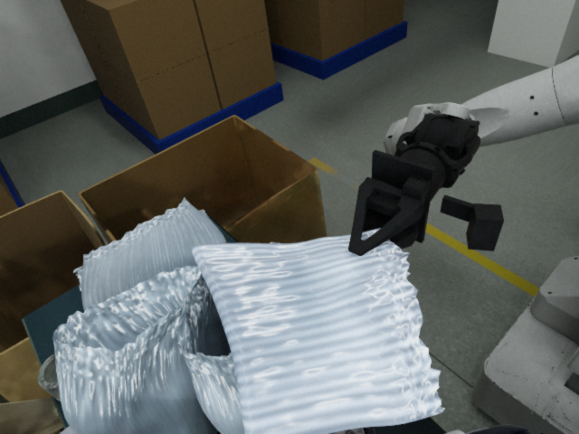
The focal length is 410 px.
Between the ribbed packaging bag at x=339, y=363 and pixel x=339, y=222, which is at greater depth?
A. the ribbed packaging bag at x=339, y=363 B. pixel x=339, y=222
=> B. pixel x=339, y=222
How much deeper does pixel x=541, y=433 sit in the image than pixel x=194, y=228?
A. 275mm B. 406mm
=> B. 406mm
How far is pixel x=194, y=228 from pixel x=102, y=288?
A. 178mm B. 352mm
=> A. 178mm
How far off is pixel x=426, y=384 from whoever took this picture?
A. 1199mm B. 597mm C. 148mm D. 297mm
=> D. 297mm
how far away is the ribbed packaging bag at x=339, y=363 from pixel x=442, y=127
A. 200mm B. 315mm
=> B. 315mm
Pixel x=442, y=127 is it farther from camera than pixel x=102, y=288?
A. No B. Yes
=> A. No
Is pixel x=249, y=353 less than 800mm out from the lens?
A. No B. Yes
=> B. Yes
